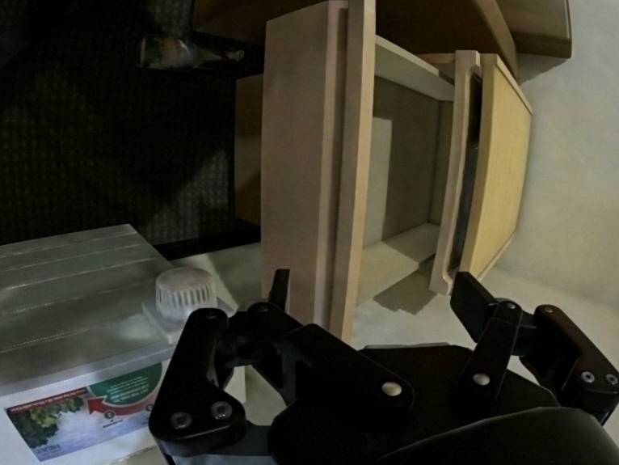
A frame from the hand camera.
Q: Do you think the drawer seen at <469, 108> or the thermostat knob seen at <184, 298> is closer to the camera?
A: The thermostat knob.
Q: Do you think the bottle seen at <179, 50> or the surface at <284, 352> is closer to the camera?
A: The surface at <284, 352>.
Q: Do you think the surface at <392, 433> or the surface at <365, 19> is closer to the camera?
A: The surface at <392, 433>.
Q: Do you think the surface at <536, 429> or the surface at <404, 2> is closer to the camera?
A: The surface at <536, 429>.
Q: I want to know how far the surface at <486, 48> is from the camera. No need to be exact.
A: 0.53 metres.
Q: Quick check: how far is the bottle seen at <179, 50> from the drawer seen at <469, 108>? No need to be exact.
A: 0.68 metres.
Q: Please tell me the depth of the surface at <449, 332> as seen from the camera. No need to be exact.
A: 0.54 metres.
Q: I want to know how far the surface at <404, 2> is from the thermostat knob seen at <184, 298>. No need to be exact.
A: 0.55 metres.
